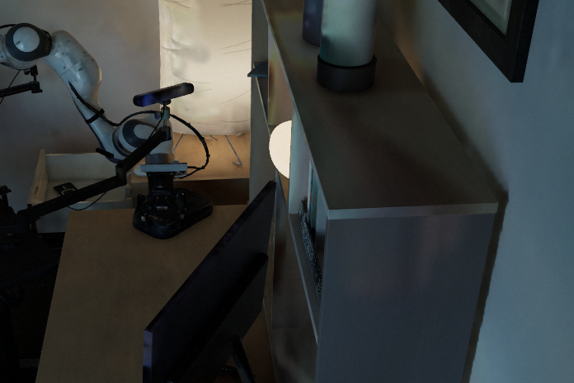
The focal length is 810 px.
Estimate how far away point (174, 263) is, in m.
2.27
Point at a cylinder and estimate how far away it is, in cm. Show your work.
Location: (341, 0)
Edges: (320, 27), (375, 30)
Size in the image = sqrt((375 - 320)^2 + (30 - 27)^2) = 55 px
Real size ≈ 9.4 cm
Depth = focal length * real size / size in the image = 810 * 9.4 / 55 = 138.4 cm
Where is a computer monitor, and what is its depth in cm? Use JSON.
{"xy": [199, 316], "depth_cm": 150.6}
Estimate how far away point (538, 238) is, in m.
1.07
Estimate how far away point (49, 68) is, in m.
3.21
